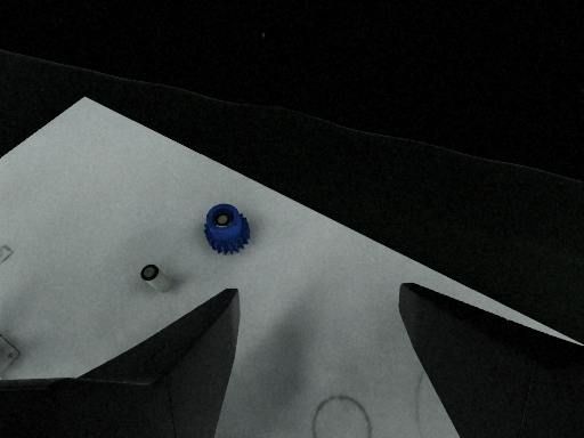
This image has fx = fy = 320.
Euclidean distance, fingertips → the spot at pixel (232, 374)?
6.0 cm

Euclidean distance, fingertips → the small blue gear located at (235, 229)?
6.2 cm

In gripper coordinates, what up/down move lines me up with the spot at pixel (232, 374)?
down 4.5 cm

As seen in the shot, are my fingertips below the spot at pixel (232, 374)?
no

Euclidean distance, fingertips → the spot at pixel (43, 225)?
16.0 cm

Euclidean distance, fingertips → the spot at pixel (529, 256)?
13.5 cm

